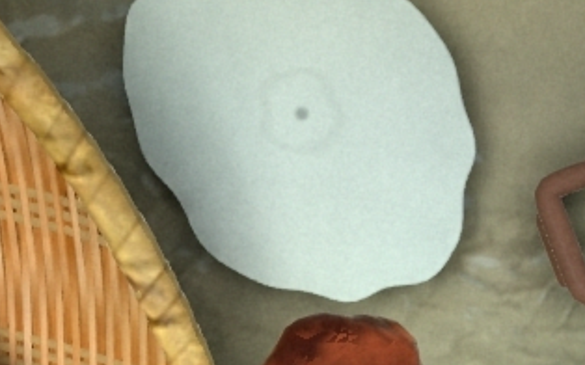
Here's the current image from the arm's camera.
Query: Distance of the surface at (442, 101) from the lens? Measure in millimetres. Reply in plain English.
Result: The surface at (442, 101) appears at a camera distance of 215 mm.
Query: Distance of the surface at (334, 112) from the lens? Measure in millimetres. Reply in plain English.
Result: The surface at (334, 112) appears at a camera distance of 216 mm.
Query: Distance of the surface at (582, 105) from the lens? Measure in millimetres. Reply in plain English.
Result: The surface at (582, 105) appears at a camera distance of 223 mm.
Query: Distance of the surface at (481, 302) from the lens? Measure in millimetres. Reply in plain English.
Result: The surface at (481, 302) appears at a camera distance of 222 mm.
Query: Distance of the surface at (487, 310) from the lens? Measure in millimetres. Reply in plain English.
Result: The surface at (487, 310) appears at a camera distance of 222 mm.
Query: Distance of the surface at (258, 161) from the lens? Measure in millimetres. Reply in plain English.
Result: The surface at (258, 161) appears at a camera distance of 217 mm.
